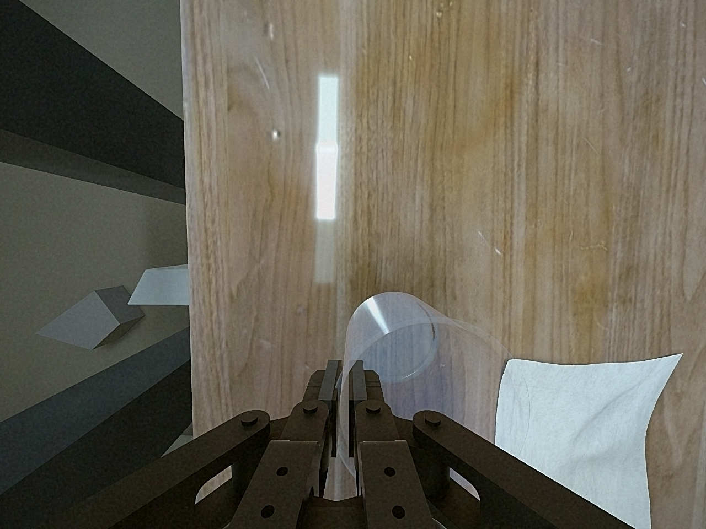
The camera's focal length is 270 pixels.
The pale slanted block located at [165, 283] vs point [126, 151]: is the first one nearer the camera? Reply YES or NO.
Answer: NO
Point [230, 237] vs point [159, 354]: is the first one nearer the camera? Reply YES or NO.
Answer: YES
Point [263, 350] vs point [183, 230]: is the first one nearer the camera? Reply YES or NO.
Answer: YES
camera to point [626, 447] distance pls
I need it in cm. No need to be exact. Just the number.
Answer: 20
Estimate the distance from the camera to point [473, 180]. I need it in cm. No need to be exact. Just the number.
Answer: 19
How far do you reckon the pale slanted block located at [165, 283] is from point [263, 350] (cm)? No need to be exact. Just the number.
Answer: 72
I'm wondering how far point [126, 151] is from point [230, 237]. I need it in cm. No need to be exact. Just the number.
Answer: 38
